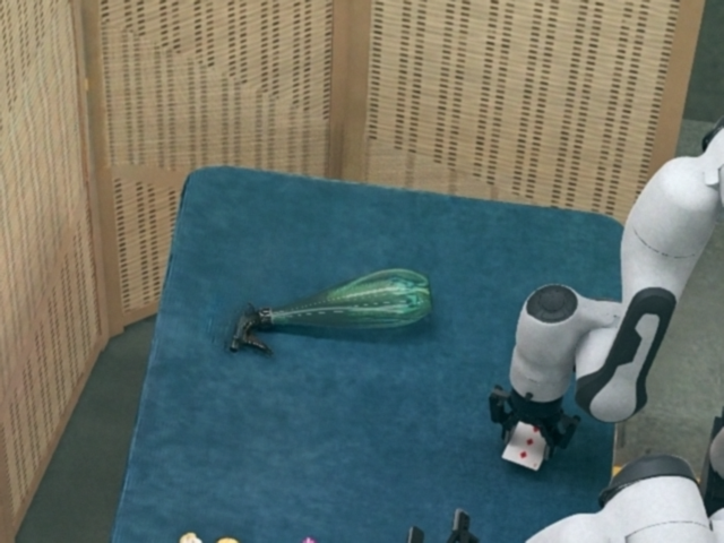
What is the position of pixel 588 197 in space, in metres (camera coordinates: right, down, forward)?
(0.411, -0.134, 5.204)

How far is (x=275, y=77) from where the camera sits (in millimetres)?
5007

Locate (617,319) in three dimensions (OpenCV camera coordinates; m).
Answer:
(0.358, 0.067, 4.029)

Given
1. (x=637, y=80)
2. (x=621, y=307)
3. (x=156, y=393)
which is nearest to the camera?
(x=621, y=307)

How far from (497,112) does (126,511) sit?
1.245 meters

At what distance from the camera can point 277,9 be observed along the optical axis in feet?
16.006

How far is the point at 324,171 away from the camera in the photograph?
527.8cm

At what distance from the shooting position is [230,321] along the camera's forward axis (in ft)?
14.493

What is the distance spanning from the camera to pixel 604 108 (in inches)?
197.48

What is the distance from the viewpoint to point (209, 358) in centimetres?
437.2

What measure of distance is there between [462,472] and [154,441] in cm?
45.9

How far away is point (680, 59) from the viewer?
487.6 centimetres

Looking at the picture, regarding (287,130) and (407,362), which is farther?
(287,130)

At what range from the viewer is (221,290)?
4.456 meters

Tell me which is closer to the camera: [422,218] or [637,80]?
[422,218]

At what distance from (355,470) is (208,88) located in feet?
3.116

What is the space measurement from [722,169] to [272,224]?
3.231ft
